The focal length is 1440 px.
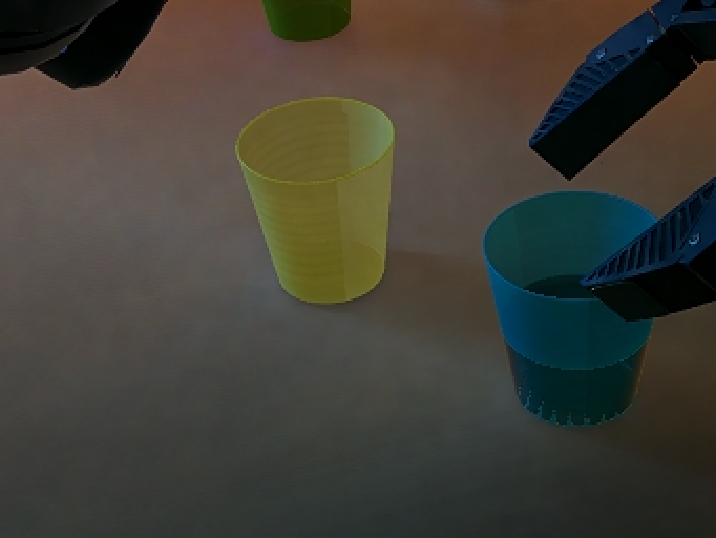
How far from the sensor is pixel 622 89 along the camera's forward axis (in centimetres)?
62.1

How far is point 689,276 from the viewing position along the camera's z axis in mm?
526

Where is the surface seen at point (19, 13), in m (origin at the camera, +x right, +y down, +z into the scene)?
(-0.082, -0.062, 0.346)

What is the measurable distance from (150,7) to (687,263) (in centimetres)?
21.4

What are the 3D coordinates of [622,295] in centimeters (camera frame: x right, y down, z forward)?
(10.0, 1.0, 54.6)

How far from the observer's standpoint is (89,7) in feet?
1.168

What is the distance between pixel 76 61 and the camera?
1.454ft

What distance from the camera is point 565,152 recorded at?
2.089ft

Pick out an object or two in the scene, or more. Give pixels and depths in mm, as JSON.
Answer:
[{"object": "yellow plastic cup", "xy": [337, 198], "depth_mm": 667}]

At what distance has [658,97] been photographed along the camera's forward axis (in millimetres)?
625

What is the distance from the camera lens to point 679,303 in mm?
542

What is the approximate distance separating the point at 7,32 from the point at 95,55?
0.233 feet

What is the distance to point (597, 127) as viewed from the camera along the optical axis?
2.069ft
